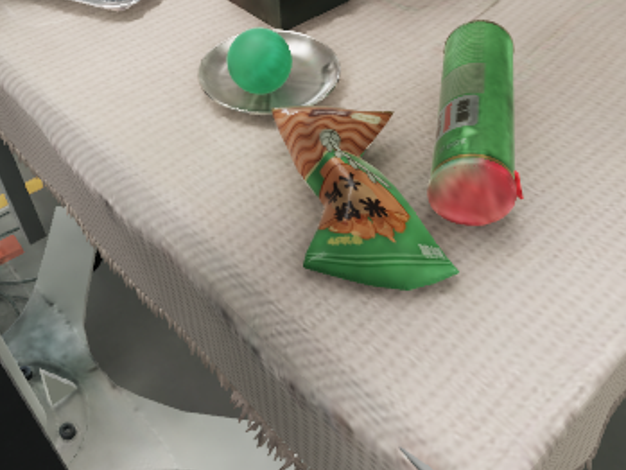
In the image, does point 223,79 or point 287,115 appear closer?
point 287,115

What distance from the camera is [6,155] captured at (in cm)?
133.2

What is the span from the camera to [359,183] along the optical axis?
51.7 cm

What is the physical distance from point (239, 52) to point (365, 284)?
25.5 centimetres

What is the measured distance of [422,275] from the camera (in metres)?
0.501

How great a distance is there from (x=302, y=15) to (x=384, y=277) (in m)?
0.370

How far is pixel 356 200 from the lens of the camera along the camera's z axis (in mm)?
510

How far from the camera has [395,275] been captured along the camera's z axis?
19.66 inches

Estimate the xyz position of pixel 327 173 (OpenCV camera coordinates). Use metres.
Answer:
(0.011, -0.048, 0.529)

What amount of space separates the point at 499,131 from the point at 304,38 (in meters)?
0.263

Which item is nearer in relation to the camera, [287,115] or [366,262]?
[366,262]

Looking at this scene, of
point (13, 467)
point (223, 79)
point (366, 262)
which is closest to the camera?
point (366, 262)

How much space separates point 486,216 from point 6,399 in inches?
15.50

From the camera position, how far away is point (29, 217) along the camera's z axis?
146.1 cm

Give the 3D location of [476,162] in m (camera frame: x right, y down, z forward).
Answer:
(0.119, -0.053, 0.504)

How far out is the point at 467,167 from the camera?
20.00 inches

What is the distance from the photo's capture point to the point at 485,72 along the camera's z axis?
0.580m
